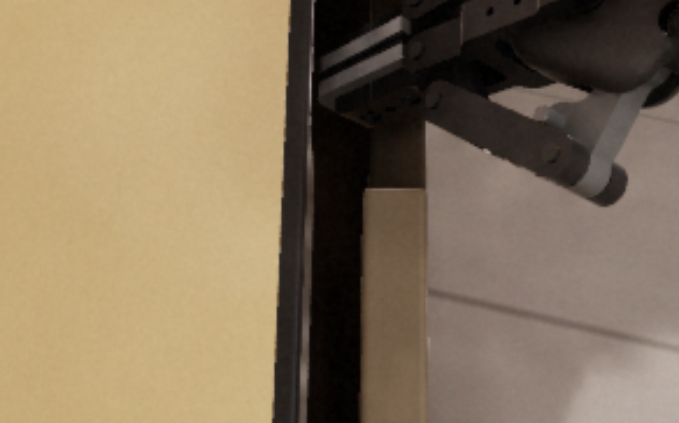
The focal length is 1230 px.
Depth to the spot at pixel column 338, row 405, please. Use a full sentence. The spot at pixel column 338, row 405 sits 17.8 in from the camera.
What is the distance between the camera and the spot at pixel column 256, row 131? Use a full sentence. The z-distance from the camera to the spot at pixel column 256, row 131 is 12.5 in.
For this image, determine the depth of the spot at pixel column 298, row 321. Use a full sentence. From the look of it, the spot at pixel column 298, row 321 is 11.7 in from the camera.
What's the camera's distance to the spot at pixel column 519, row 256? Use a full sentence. In camera coordinates, the spot at pixel column 519, row 256 has a depth of 27.8 in.
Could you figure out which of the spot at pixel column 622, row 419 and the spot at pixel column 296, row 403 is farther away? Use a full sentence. Between the spot at pixel column 296, row 403 and the spot at pixel column 622, row 419, the one that lies farther from the camera is the spot at pixel column 622, row 419.
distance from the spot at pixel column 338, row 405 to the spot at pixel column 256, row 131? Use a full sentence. Measured in 3D, the distance from the spot at pixel column 338, row 405 to the spot at pixel column 256, row 131 is 6.5 in.
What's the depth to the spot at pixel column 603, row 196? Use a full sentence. The photo places the spot at pixel column 603, row 196 at a depth of 12.1 in.
